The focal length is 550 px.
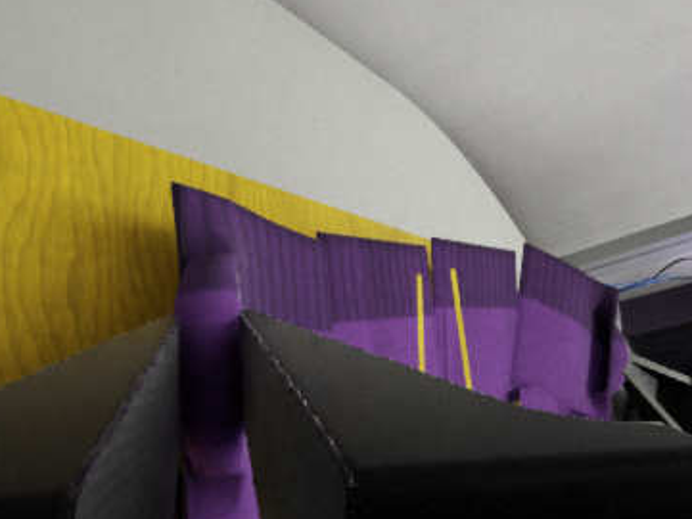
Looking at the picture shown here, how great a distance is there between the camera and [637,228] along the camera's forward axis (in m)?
0.942

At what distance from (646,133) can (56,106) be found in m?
0.836

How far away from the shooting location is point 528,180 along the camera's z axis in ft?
3.087

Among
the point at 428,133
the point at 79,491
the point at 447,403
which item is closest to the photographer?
the point at 79,491

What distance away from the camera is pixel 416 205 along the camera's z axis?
24.31 inches

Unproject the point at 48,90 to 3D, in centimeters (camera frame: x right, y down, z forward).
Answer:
(-14.9, -8.5, 25.8)

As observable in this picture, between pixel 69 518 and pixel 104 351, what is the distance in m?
0.043

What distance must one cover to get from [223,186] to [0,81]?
143 mm

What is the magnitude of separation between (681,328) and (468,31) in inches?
42.05

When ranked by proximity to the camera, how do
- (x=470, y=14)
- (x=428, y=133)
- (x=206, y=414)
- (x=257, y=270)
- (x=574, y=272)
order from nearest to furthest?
(x=206, y=414), (x=257, y=270), (x=574, y=272), (x=470, y=14), (x=428, y=133)

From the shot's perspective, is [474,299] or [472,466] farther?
[474,299]

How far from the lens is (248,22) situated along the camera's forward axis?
1.478ft

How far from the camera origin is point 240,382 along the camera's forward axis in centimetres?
9.8

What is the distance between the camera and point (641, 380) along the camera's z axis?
372mm

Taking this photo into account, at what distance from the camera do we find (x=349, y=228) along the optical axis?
0.809 feet

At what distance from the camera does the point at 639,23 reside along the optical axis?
0.712 metres

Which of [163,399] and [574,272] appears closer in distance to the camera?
[163,399]

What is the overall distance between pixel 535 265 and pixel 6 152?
11.03 inches

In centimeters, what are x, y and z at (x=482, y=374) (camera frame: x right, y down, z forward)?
(6.5, 5.7, 28.0)

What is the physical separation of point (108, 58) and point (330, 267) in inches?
8.18

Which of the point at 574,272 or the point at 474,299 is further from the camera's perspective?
the point at 574,272

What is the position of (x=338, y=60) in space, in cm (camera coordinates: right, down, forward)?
(-1.1, -20.7, 57.9)

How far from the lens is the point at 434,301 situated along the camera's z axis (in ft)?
0.840
